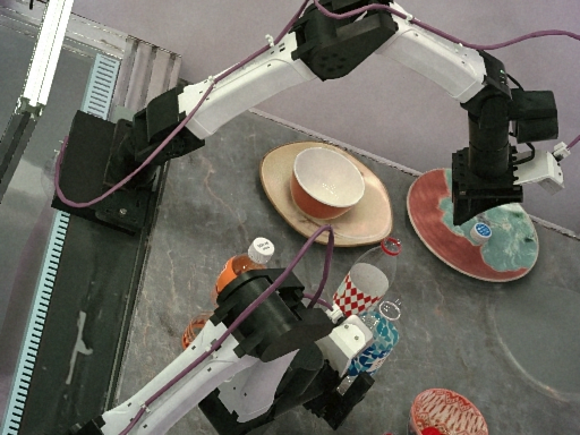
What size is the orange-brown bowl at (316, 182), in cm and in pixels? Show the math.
Real size ≈ 11.1 cm
Opposite edges: (296, 156), (349, 209)
Size in the image = √((349 − 296)² + (209 − 156)²) = 75 px
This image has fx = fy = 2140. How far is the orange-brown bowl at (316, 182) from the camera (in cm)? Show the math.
Depth = focal length × real size ÷ size in the image = 2140 × 11.1 ÷ 75 = 316.7 cm
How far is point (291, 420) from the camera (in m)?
2.870
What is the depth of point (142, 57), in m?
3.238
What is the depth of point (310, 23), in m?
2.851
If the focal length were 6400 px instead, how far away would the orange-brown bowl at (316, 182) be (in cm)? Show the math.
Depth = focal length × real size ÷ size in the image = 6400 × 11.1 ÷ 75 = 947.2 cm
